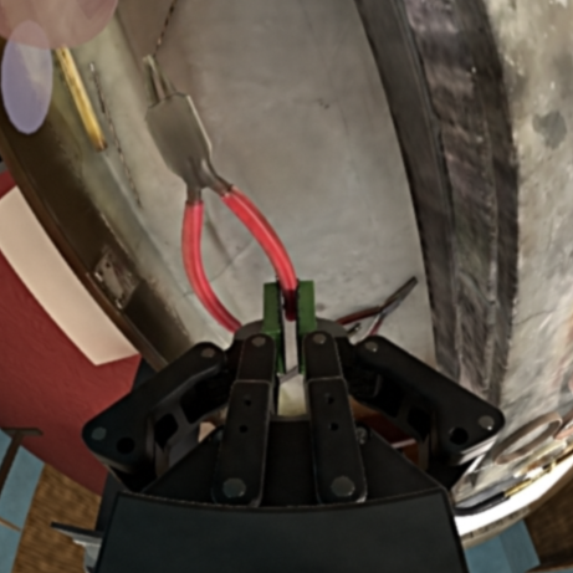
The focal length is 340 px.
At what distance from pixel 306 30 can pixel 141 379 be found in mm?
697

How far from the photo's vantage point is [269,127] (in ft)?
0.830

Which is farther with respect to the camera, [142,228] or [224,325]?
[142,228]

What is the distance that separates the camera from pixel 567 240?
3.73 inches

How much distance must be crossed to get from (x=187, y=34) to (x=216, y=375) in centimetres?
24.7

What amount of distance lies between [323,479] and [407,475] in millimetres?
23

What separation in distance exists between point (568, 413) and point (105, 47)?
0.485 metres

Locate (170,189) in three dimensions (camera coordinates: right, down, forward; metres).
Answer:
(-0.106, -0.086, 0.287)

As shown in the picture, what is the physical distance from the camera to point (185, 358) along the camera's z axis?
0.115 metres

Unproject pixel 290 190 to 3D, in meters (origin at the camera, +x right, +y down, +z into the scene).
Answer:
(0.003, -0.084, 0.288)

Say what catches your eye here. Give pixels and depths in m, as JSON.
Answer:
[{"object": "thin yellow rod", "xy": [66, 64], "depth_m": 0.201}, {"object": "red-handled pliers", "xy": [178, 114], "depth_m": 0.106}]

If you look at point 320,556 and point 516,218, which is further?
point 516,218

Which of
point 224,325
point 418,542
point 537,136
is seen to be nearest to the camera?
point 418,542

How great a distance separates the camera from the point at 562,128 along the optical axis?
0.070 meters

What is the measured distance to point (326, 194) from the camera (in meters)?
0.290

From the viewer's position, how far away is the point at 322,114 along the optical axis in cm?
24.6

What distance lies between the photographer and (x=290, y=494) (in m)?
0.077

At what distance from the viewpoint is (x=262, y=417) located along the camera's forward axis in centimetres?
9.1
